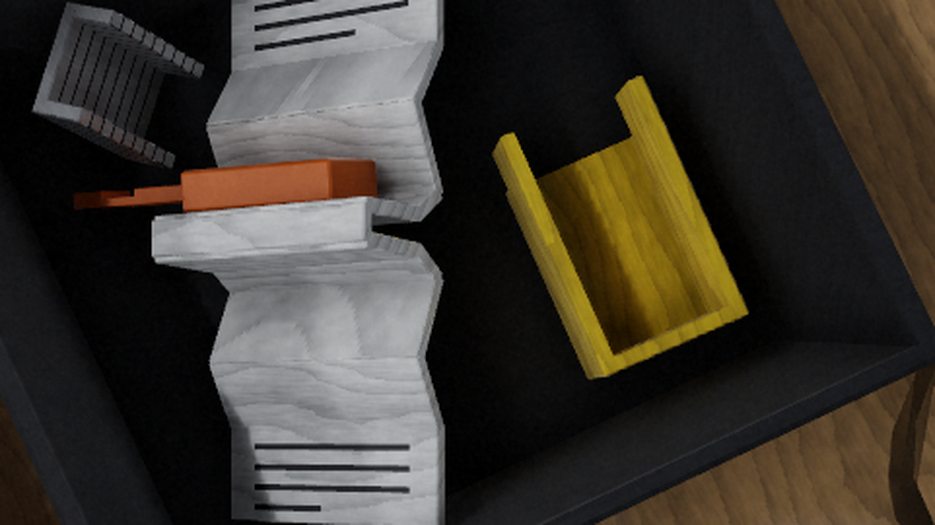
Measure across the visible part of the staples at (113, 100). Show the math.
True size ≈ 2.5 cm
Edge pixels: (99, 145), (138, 25)
Size in pixels = √((138 - 99)² + (145 - 25)²) = 126 px
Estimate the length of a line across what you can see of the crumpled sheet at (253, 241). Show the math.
True size ≈ 5.1 cm
Edge pixels: (152, 242), (415, 241)
Size in pixels = √((415 - 152)² + (242 - 241)²) = 263 px
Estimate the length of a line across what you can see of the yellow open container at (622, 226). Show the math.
True size ≈ 3.4 cm
Edge pixels: (536, 265), (695, 194)
Size in pixels = √((695 - 536)² + (265 - 194)²) = 174 px
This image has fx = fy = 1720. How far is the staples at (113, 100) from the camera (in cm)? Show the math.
Depth = focal length · true size / size in pixels = 1720 · 2.5 / 126 = 34.1 cm
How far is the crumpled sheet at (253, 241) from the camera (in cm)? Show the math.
Depth = focal length · true size / size in pixels = 1720 · 5.1 / 263 = 33.4 cm
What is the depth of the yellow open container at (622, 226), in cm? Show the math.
Depth = focal length · true size / size in pixels = 1720 · 3.4 / 174 = 33.6 cm
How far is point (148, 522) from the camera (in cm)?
33.5
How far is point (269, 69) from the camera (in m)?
0.343
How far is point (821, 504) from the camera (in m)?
0.355
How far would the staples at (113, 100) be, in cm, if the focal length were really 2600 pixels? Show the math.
Depth = focal length · true size / size in pixels = 2600 · 2.5 / 126 = 51.6 cm
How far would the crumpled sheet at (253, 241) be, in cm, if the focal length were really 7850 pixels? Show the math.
Depth = focal length · true size / size in pixels = 7850 · 5.1 / 263 = 152.2 cm
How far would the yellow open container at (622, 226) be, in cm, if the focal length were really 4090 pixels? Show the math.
Depth = focal length · true size / size in pixels = 4090 · 3.4 / 174 = 79.9 cm
